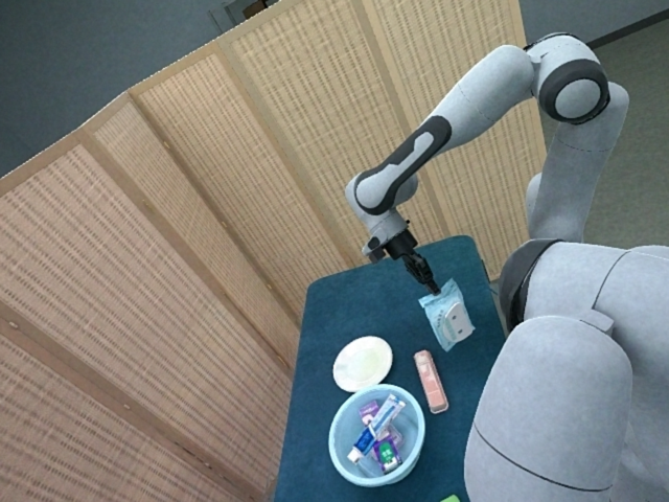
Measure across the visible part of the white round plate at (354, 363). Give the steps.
True span ≈ 20.0 cm
Edge pixels: (333, 374), (391, 352)
Span in the image = √((391 − 333)² + (374 − 352)²) = 62 px
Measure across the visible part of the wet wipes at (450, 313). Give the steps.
True span ≈ 9.8 cm
Edge pixels: (430, 323), (465, 307)
Span in the image = √((465 − 430)² + (323 − 307)²) = 38 px
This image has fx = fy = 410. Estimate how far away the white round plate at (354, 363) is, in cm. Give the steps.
Depth = focal length × true span / span in the image = 410 × 20.0 / 62 = 132.3 cm
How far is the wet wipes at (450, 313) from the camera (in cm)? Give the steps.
Depth = focal length × true span / span in the image = 410 × 9.8 / 38 = 105.7 cm
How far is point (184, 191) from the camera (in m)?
1.751
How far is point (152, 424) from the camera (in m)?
1.478
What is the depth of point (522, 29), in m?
1.512
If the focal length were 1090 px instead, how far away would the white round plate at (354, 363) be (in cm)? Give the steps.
Depth = focal length × true span / span in the image = 1090 × 20.0 / 62 = 351.6 cm
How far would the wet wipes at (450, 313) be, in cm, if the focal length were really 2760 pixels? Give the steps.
Depth = focal length × true span / span in the image = 2760 × 9.8 / 38 = 711.8 cm
